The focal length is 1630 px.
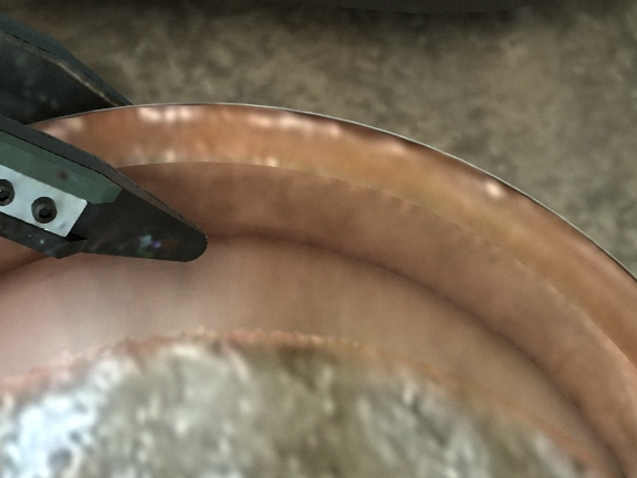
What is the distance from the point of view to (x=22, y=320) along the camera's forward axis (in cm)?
38.6

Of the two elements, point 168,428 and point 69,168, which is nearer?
point 69,168

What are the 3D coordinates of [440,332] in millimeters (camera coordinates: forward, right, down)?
(392, 29, 23)

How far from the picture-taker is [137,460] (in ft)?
1.23

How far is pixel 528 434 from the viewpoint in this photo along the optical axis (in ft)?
1.26

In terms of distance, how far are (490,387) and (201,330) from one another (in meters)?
0.07

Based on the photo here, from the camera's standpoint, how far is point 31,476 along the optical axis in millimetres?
372

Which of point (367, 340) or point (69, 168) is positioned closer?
point (69, 168)

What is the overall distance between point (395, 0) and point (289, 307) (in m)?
0.22

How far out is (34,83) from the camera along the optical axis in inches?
15.12

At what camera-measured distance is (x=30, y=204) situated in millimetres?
336

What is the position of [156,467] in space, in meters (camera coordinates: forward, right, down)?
(0.374, -0.037, 0.053)

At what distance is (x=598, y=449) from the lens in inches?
15.13

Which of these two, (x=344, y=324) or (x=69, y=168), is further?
(x=344, y=324)

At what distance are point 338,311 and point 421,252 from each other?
0.083 feet

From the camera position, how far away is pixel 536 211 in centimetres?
37.6

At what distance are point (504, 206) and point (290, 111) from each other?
5.5cm

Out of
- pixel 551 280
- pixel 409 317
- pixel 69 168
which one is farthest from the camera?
pixel 409 317

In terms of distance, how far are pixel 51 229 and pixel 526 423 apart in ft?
0.40

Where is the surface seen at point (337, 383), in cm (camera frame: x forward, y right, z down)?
(38.6, 0.5, 3.4)

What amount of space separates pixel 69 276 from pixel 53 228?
0.167ft

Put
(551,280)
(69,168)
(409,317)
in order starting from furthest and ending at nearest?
1. (409,317)
2. (551,280)
3. (69,168)

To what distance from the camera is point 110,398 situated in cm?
38.0
